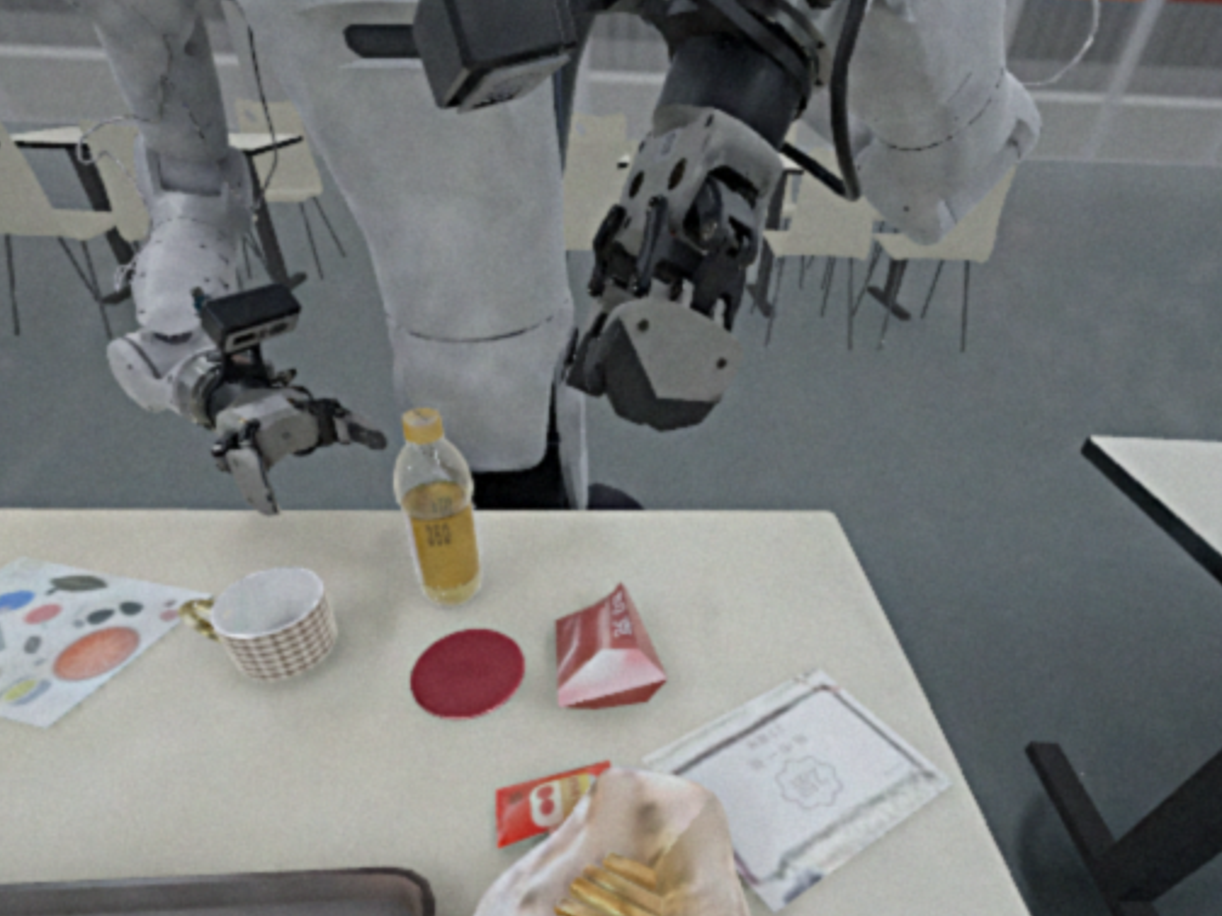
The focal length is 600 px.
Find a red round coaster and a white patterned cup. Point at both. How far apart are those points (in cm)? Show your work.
Red round coaster: pixel (462, 686), depth ≈ 48.2 cm
White patterned cup: pixel (278, 632), depth ≈ 44.7 cm
Gap across the image ≈ 13.7 cm
Depth gap = 48.2 − 44.7 = 3.5 cm
Distance = √(gap across the image² + depth gap²) = √(13.7² + 3.5²) = 14.1 cm
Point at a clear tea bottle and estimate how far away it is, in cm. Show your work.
Location: (443, 540)
Edges: (405, 526), (473, 517)
Size in the image = √((473 − 405)² + (526 − 517)²) = 69 px
Physical size ≈ 5.5 cm
Distance = focal length × physical size / size in the image = 600 × 5.5 / 69 = 47.8 cm
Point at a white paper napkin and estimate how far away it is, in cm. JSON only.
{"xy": [788, 798], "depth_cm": 41.9}
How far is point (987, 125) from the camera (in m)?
0.394
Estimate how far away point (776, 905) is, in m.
0.365
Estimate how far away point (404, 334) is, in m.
0.684
